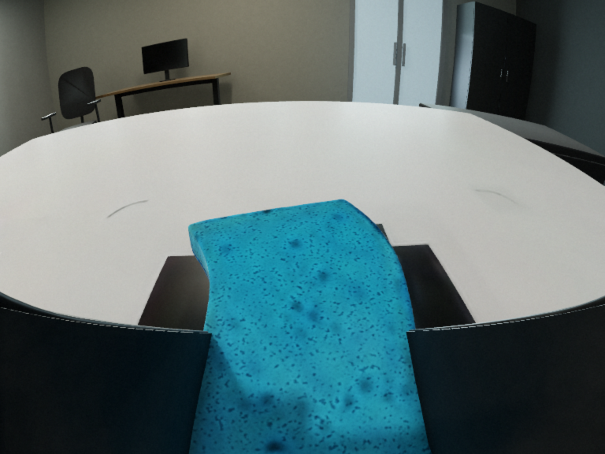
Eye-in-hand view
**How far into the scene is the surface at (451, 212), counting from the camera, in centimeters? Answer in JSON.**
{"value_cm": 19.8}

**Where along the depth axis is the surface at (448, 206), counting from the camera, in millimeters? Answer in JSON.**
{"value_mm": 205}

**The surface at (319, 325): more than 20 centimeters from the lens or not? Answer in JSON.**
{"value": false}

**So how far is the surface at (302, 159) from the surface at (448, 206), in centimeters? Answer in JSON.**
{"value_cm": 14.6}

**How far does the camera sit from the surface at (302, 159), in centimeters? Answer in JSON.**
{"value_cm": 28.6}

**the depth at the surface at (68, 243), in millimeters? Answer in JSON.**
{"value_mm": 163}

